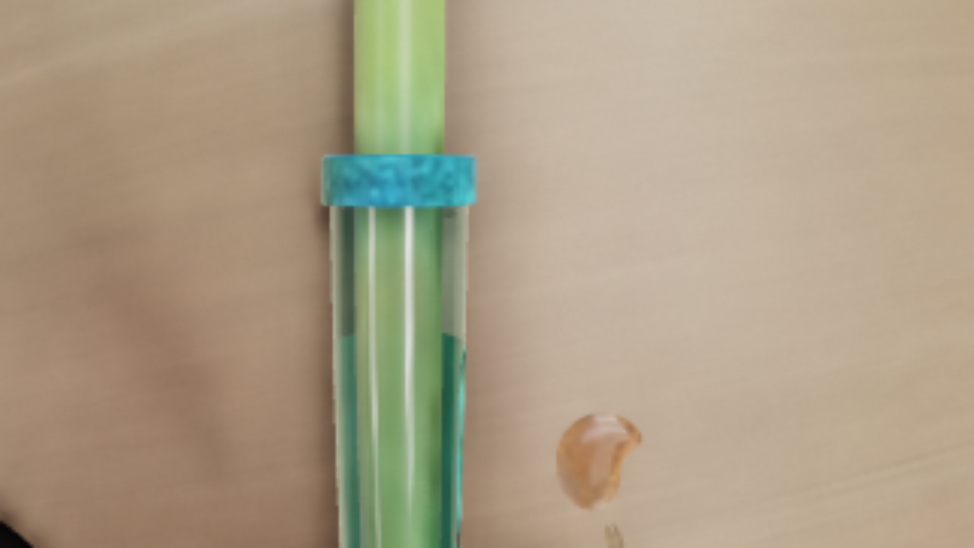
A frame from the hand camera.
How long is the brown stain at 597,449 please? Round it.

1 inch

